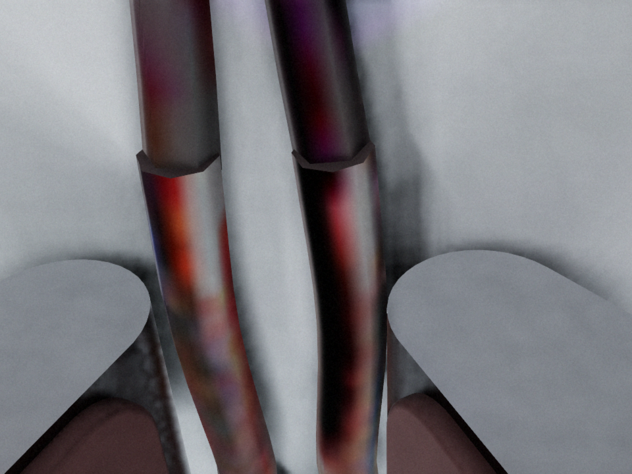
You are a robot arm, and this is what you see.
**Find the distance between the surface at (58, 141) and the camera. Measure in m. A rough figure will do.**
Looks like 0.09 meters.

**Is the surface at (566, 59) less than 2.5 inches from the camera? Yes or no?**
no

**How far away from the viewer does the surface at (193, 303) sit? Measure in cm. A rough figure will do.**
Close to 9 centimeters.

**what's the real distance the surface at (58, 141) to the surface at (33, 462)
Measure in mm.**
Approximately 36 millimeters.

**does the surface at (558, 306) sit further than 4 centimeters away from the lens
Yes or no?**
yes

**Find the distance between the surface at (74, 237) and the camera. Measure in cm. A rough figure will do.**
I'd say 10 centimeters.

